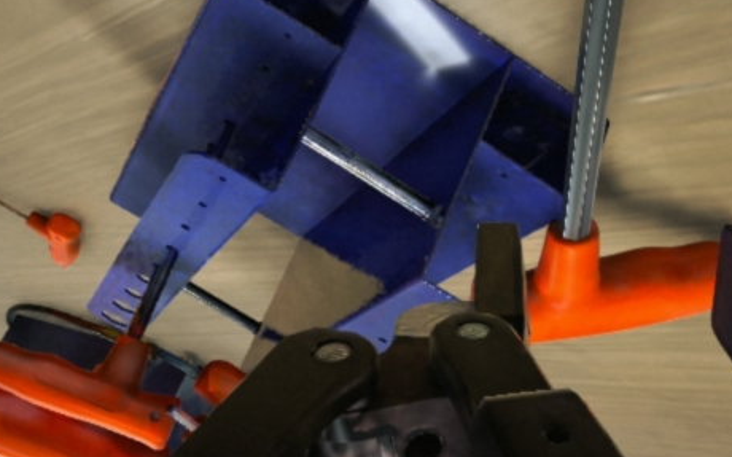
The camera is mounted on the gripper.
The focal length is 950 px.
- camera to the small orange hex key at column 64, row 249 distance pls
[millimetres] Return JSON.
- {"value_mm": 556}
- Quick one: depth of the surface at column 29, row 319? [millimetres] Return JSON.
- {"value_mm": 771}
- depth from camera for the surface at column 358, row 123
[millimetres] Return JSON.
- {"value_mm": 349}
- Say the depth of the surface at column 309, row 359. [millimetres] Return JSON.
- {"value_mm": 120}
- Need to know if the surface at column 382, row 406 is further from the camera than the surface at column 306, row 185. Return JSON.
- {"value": false}
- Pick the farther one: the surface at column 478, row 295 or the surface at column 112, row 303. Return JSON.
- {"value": "surface at column 112, row 303"}
